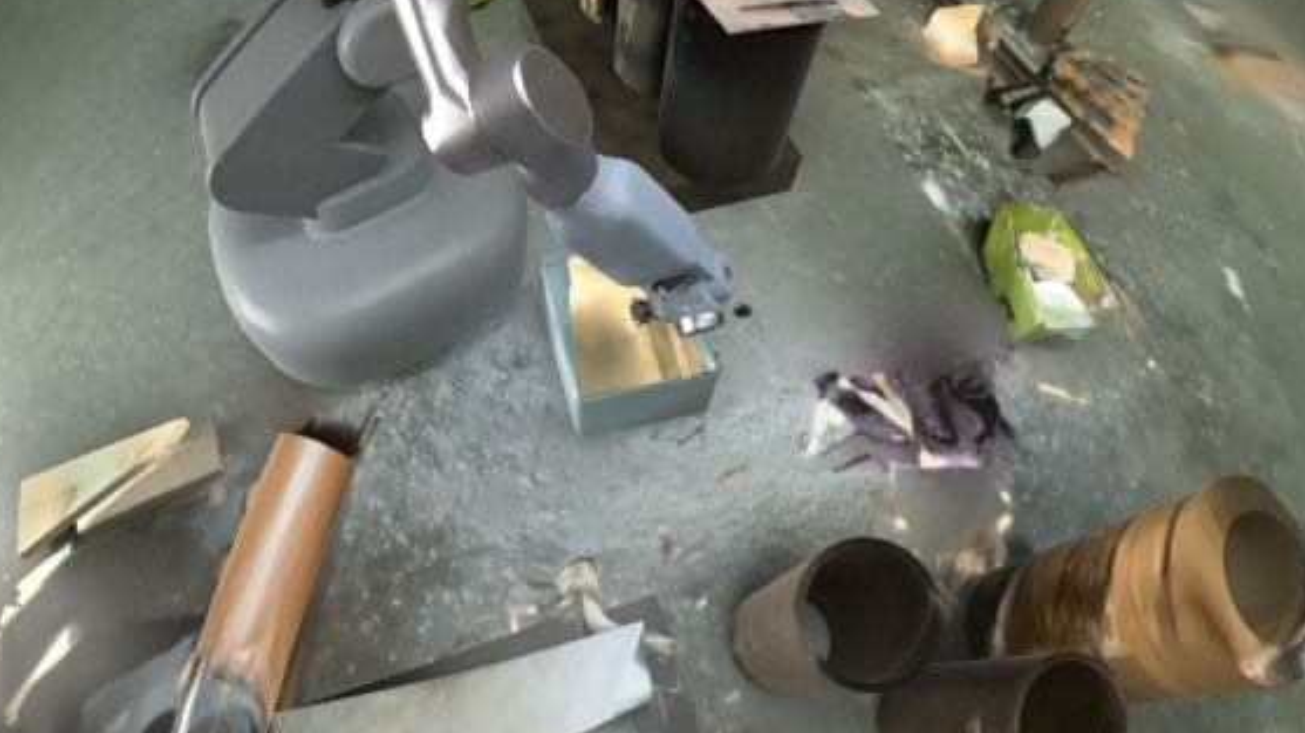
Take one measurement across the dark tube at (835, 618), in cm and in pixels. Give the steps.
Physical span ≈ 17.0 cm
Endpoints: (833, 543), (838, 692)
Span in the image = √((838 - 833)² + (692 - 543)²) = 149 px
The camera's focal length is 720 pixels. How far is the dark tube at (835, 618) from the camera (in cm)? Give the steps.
Depth = focal length · physical span / span in the image = 720 · 17.0 / 149 = 82.1 cm
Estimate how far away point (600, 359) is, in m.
1.12
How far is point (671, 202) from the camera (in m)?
0.73
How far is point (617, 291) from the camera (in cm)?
116.9
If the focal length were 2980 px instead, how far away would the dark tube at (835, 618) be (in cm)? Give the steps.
Depth = focal length · physical span / span in the image = 2980 · 17.0 / 149 = 340.0 cm
